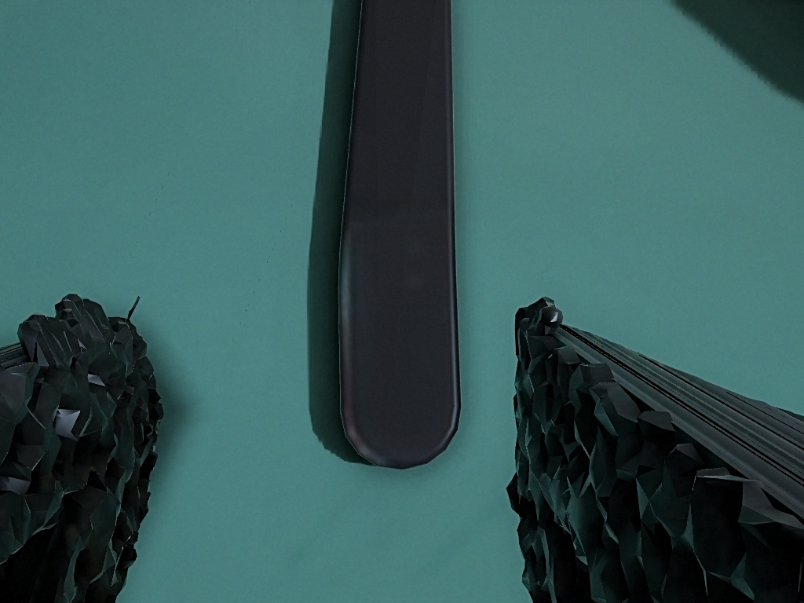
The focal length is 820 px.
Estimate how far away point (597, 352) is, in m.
0.060
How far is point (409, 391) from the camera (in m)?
0.126
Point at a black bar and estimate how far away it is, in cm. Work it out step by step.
Pixel: (400, 367)
Edge pixels: (340, 235), (455, 233)
Apparent span = √((455 - 340)² + (235 - 233)²) = 115 px
True span ≈ 1.8 cm
Distance from the camera = focal length × true span / apparent span = 820 × 1.8 / 115 = 12.8 cm
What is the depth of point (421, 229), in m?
0.131
